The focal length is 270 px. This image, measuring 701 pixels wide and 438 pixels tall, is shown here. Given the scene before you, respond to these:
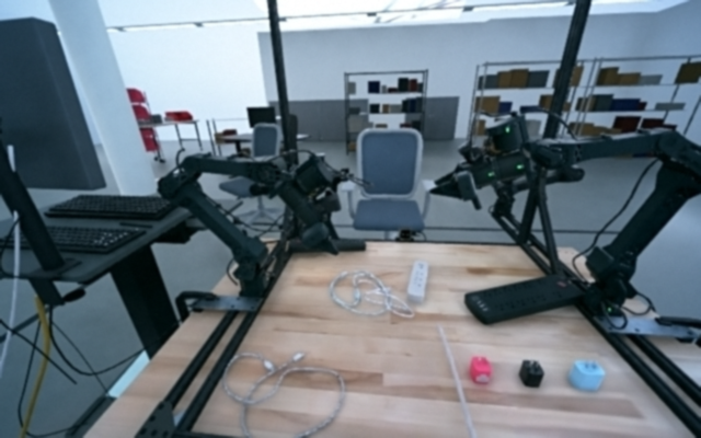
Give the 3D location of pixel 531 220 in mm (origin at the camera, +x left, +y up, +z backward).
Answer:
(-645, -6, -968)

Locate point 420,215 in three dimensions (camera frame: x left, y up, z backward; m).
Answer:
(-0.503, 0.028, -1.969)

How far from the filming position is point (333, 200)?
641mm

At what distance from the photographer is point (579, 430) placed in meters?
0.46

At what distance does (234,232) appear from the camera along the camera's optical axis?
0.71 meters

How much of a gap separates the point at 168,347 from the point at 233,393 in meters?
0.23

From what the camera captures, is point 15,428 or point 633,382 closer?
point 633,382

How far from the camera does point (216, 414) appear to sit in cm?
49.8

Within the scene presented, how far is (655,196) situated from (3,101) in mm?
1403

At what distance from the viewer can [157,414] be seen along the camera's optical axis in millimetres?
477

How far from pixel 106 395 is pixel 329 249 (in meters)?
1.36

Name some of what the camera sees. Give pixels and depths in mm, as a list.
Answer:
- large black power strip (547,292): 717 mm
- white power strip (420,267): 860 mm
- pink usb charger plug (477,369): 527 mm
- keyboard (115,240): 692 mm

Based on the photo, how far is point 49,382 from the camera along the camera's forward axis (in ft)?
4.54

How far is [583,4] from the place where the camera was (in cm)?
72.2

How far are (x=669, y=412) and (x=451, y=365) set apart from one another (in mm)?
369

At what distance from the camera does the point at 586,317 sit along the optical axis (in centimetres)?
68.6

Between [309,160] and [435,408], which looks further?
[309,160]
